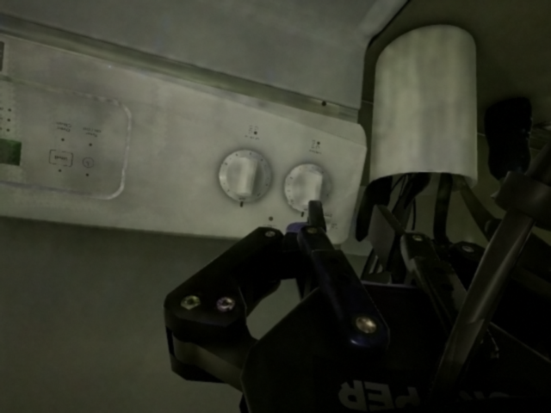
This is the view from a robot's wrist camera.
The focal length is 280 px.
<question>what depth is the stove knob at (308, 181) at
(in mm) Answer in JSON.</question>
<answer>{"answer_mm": 303}</answer>
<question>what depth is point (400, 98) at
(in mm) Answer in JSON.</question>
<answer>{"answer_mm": 326}</answer>
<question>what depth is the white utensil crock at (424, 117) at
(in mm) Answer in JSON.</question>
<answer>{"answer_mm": 306}</answer>
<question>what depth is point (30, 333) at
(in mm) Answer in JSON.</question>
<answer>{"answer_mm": 317}</answer>
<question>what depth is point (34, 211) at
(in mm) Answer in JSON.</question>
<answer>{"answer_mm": 261}</answer>
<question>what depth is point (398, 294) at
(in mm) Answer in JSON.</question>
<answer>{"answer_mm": 90}</answer>
